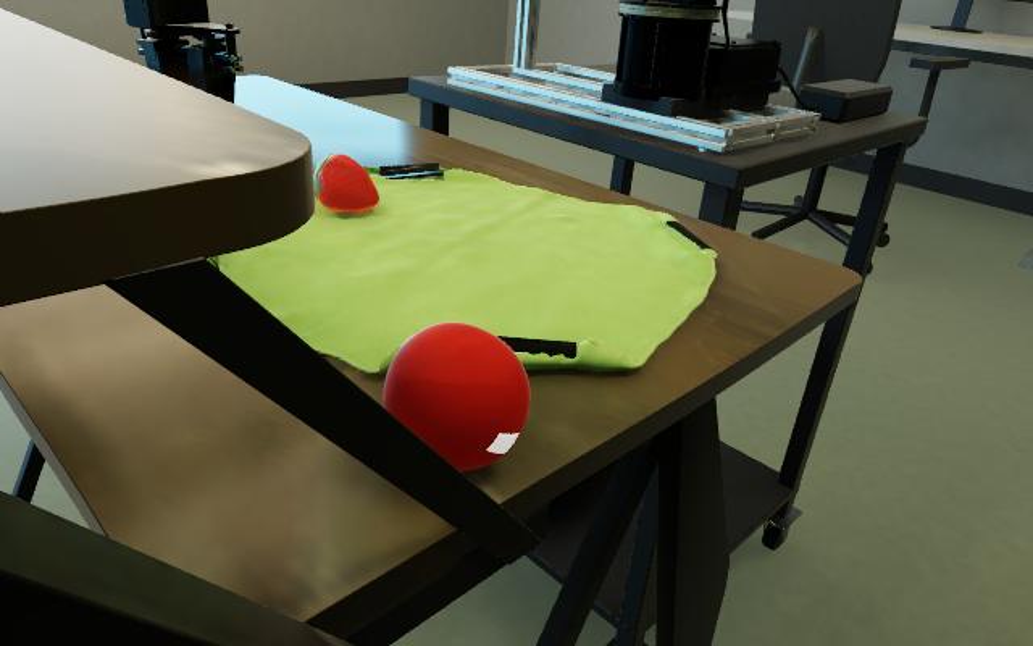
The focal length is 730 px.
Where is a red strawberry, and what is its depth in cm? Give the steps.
Location: (333, 171)
Edges: (346, 155), (346, 211)
Size in pixels = 211 − 155 = 56 px
True size ≈ 3.7 cm
Depth = focal length × true size ÷ size in pixels = 730 × 3.7 ÷ 56 = 48.2 cm
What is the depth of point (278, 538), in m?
0.229
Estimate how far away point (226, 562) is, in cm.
21.9
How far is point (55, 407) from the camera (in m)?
0.281
